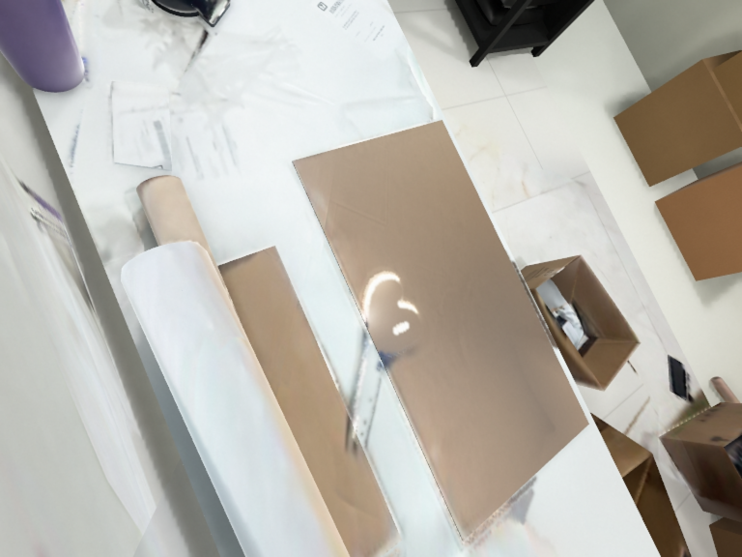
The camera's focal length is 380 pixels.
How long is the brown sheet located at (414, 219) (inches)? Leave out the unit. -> 21.8
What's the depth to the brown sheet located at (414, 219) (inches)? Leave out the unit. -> 23.0
